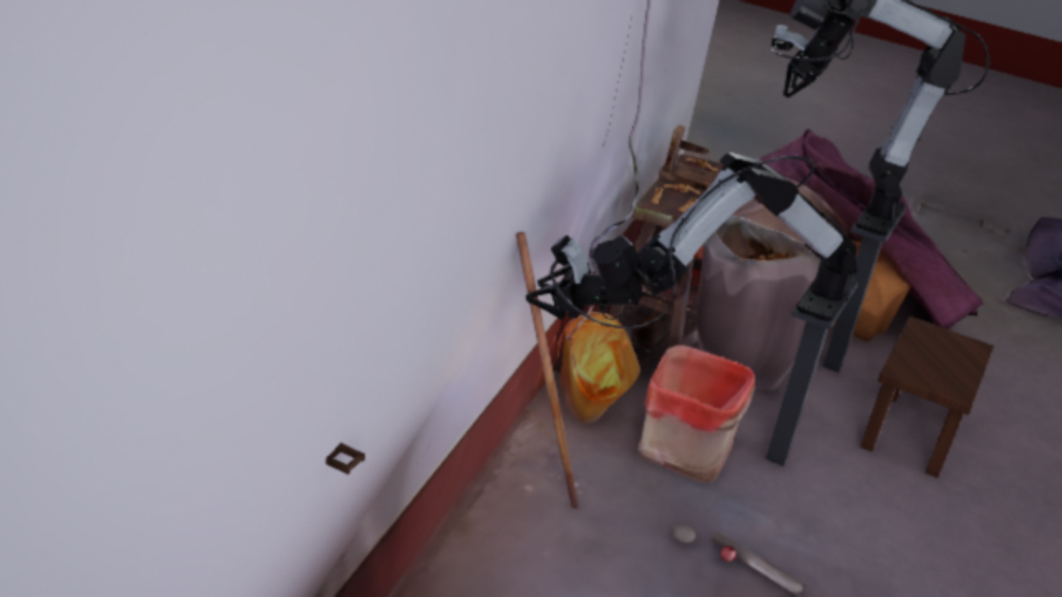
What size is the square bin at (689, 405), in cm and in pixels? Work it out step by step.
Actual span: about 27.2 cm
Edges: (668, 470), (714, 355)
Apparent span = sqrt((714 - 668)^2 + (470 - 355)^2) = 124 px
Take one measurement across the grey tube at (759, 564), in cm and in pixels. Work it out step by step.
Actual span: about 20.4 cm
Edges: (713, 535), (804, 592)
Apparent span = sqrt((804 - 713)^2 + (592 - 535)^2) = 107 px
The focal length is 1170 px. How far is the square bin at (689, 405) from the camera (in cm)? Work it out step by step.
Distance from the camera = focal length * actual span / apparent span = 1170 * 27.2 / 124 = 256.6 cm
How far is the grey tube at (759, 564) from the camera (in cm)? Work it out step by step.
Distance from the camera = focal length * actual span / apparent span = 1170 * 20.4 / 107 = 223.1 cm
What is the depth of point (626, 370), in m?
2.611
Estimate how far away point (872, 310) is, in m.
2.991
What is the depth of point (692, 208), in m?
2.085
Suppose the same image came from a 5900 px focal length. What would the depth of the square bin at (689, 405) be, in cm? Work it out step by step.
Distance from the camera = focal length * actual span / apparent span = 5900 * 27.2 / 124 = 1294.2 cm
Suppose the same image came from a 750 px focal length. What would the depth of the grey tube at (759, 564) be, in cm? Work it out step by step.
Distance from the camera = focal length * actual span / apparent span = 750 * 20.4 / 107 = 143.0 cm
